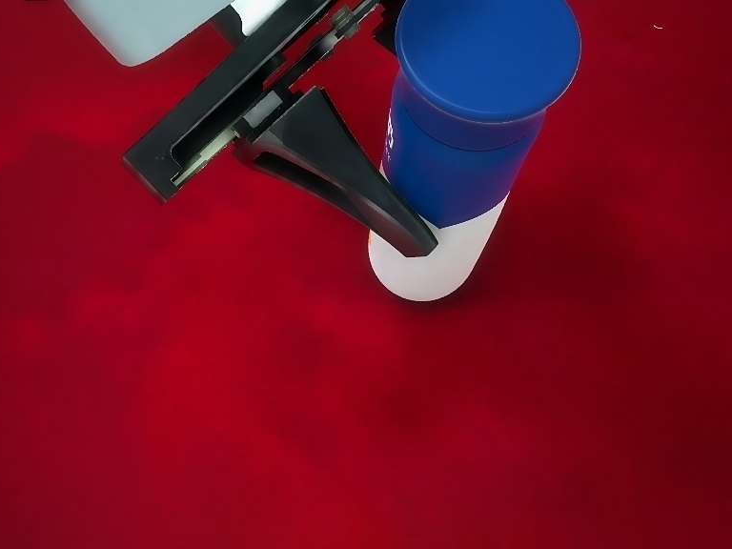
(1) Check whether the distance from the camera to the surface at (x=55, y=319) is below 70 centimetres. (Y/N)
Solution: Y
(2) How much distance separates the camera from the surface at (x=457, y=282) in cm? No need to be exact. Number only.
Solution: 32
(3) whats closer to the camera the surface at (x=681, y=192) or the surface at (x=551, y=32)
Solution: surface at (x=551, y=32)
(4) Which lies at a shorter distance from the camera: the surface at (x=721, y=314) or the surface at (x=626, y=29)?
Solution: surface at (x=721, y=314)
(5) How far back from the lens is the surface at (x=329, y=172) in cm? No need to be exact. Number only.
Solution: 23
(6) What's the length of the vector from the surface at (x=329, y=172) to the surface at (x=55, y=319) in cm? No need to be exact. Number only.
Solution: 19
